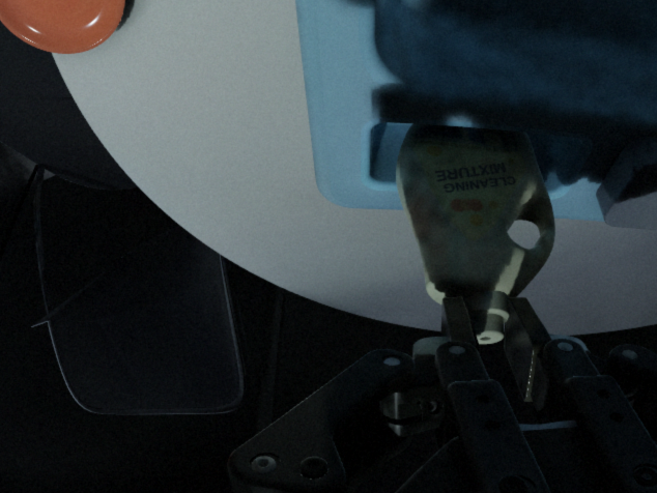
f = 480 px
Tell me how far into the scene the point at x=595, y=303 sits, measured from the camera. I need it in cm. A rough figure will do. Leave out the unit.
55
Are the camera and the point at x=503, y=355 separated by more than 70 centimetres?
yes
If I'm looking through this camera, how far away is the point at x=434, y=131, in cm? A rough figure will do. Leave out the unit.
19
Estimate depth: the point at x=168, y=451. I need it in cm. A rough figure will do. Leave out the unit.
112
